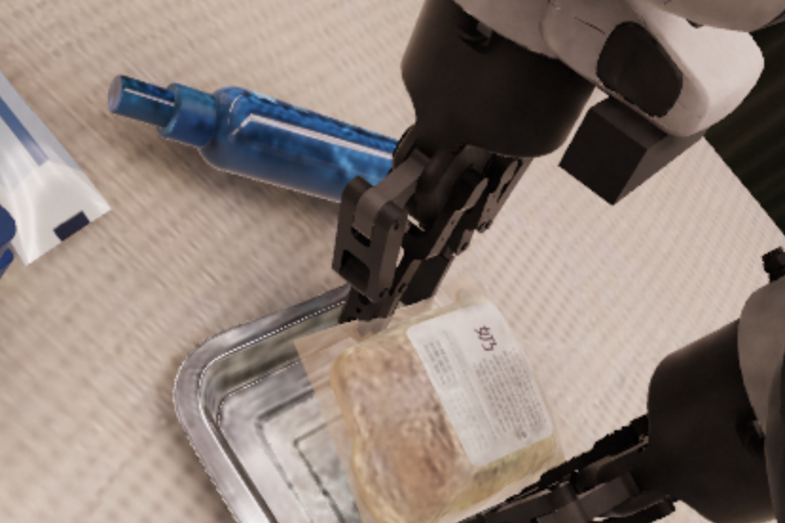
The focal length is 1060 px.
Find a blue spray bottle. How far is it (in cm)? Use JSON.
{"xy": [237, 129], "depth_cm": 49.7}
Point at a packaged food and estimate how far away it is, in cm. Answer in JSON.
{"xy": [463, 438], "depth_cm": 46.6}
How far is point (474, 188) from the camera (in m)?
0.43
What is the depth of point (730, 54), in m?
0.38
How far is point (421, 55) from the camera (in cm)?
40.2
